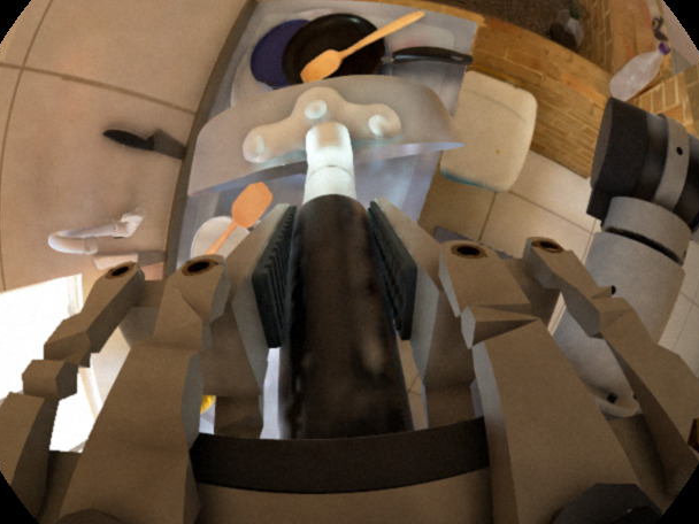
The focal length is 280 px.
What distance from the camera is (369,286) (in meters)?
0.06

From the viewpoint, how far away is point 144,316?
0.04 metres

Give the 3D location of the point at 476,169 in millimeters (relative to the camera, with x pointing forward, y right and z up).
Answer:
(760, 385, 279)

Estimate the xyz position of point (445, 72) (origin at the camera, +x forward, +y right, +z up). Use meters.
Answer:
(0.408, 0.175, 0.341)

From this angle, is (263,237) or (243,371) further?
(263,237)

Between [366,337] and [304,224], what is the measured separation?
4.3 cm

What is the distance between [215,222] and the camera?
529 mm

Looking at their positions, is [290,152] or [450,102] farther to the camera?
[450,102]

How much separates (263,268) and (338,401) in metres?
0.03

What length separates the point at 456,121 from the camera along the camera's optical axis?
744mm

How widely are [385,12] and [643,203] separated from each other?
0.56 metres

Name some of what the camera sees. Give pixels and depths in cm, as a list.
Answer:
- black handled knife (123, 138): 36.2 cm

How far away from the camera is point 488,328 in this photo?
0.088ft

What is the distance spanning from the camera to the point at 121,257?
45.5 cm

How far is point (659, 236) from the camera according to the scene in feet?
0.44

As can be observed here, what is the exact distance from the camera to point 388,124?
15.0 cm

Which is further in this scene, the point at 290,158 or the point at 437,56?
the point at 437,56

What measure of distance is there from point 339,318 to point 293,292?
0.02 metres
